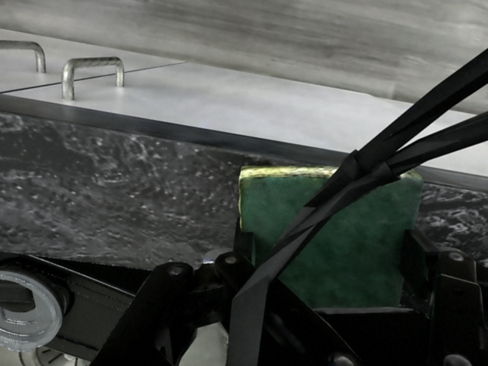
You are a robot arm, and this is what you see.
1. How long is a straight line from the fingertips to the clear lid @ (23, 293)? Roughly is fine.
Distance is 29 centimeters.
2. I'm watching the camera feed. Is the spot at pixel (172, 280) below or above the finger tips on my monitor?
In the photo, the spot at pixel (172, 280) is below the finger tips.
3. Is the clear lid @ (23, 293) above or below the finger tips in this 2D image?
In the 2D image, the clear lid @ (23, 293) is below the finger tips.
